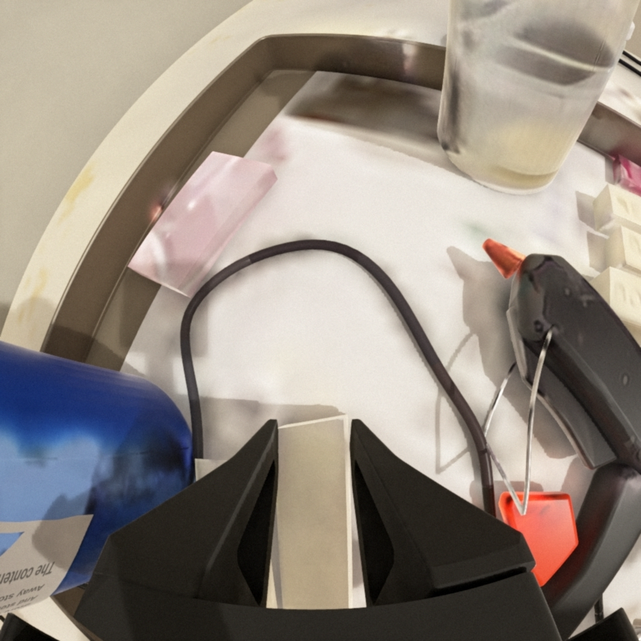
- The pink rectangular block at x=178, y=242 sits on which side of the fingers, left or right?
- Left, that's it.
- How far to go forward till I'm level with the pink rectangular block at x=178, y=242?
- 6.6 cm or so.
